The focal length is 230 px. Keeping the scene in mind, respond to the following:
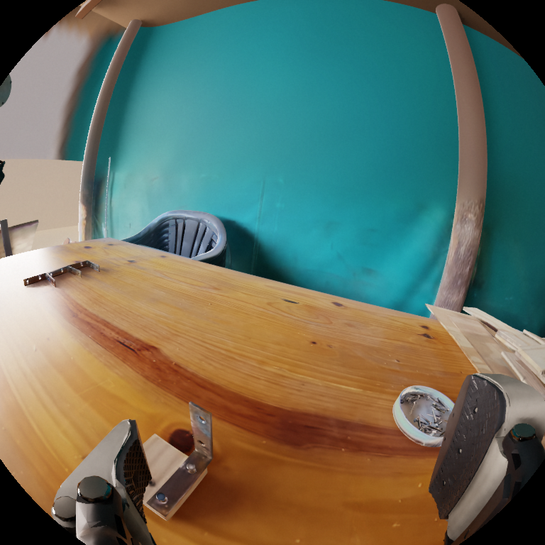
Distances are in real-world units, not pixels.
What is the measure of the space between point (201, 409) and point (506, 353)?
55.6 cm

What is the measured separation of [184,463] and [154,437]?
0.107ft

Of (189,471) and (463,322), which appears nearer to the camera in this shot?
(189,471)

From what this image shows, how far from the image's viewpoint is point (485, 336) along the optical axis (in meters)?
0.379

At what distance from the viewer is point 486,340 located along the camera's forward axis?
0.361 m

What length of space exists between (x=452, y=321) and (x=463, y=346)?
0.483 feet

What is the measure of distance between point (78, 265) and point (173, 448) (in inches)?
19.50

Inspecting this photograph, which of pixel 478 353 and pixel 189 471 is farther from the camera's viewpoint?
pixel 478 353

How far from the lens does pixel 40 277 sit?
0.296 meters

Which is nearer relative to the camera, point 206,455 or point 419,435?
point 206,455

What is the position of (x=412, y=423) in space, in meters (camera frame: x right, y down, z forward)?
(0.151, 0.162, 0.174)

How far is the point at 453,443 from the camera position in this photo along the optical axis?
0.047m

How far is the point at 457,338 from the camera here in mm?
369

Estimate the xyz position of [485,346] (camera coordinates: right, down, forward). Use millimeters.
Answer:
(479, 167, 331)

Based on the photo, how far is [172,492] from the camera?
0.283ft

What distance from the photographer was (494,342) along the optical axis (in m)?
0.351

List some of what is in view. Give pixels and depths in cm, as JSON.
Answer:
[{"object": "metal angle bracket", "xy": [171, 494], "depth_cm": 8.5}, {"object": "small square wooden block", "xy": [162, 469], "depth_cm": 10.2}, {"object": "pale wooden board", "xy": [519, 337], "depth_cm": 29.5}]

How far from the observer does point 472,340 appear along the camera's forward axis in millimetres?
356
